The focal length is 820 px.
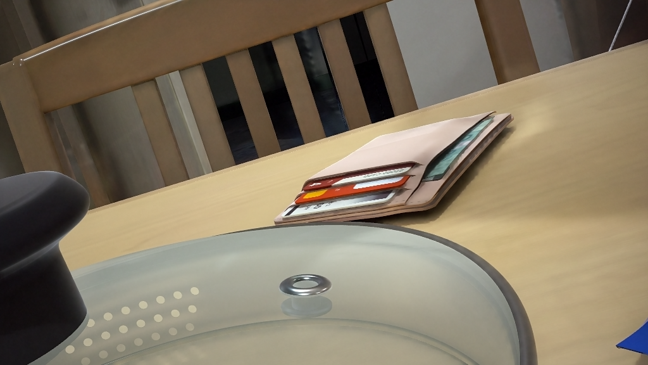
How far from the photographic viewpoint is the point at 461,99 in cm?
49.3

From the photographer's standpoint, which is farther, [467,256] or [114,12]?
[114,12]

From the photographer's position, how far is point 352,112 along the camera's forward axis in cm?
76.9

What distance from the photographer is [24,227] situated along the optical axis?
0.468 feet

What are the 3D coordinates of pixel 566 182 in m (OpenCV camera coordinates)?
(0.091, 0.000, 0.308)

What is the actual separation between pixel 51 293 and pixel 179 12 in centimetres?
62.7

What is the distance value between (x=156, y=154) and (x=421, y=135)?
43.1 cm

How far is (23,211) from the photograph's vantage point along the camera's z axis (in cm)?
14.5

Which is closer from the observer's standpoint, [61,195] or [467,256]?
[61,195]

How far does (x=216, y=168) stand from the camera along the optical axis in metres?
0.772

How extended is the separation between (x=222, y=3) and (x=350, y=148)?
0.346 m

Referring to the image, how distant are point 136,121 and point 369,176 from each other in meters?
1.627

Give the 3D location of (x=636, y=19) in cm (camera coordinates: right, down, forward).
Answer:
(66.2, -34.3, 172.7)

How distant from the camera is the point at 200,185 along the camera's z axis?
485 millimetres

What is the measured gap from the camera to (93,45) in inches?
29.15

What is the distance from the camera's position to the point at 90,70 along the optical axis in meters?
0.741
